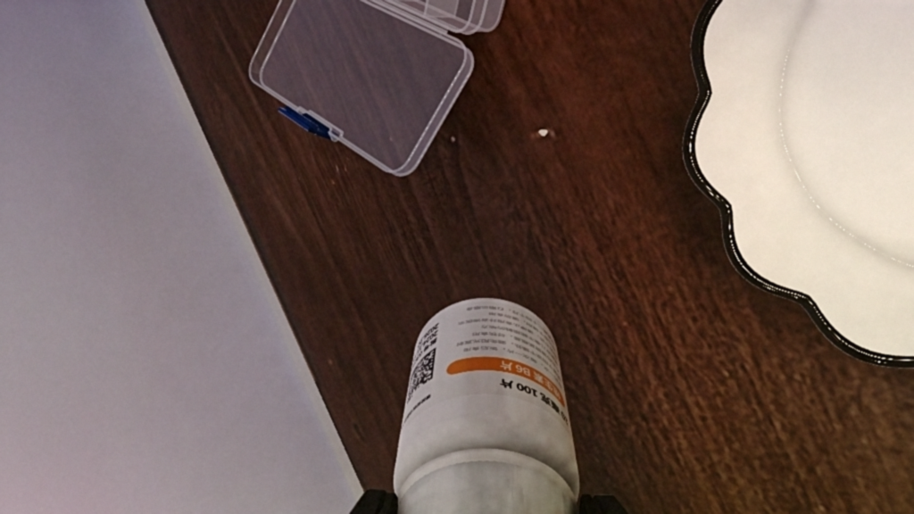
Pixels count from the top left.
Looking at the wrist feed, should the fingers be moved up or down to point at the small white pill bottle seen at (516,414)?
up

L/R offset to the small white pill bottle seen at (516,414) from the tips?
right 0.4cm

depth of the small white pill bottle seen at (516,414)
9.4cm

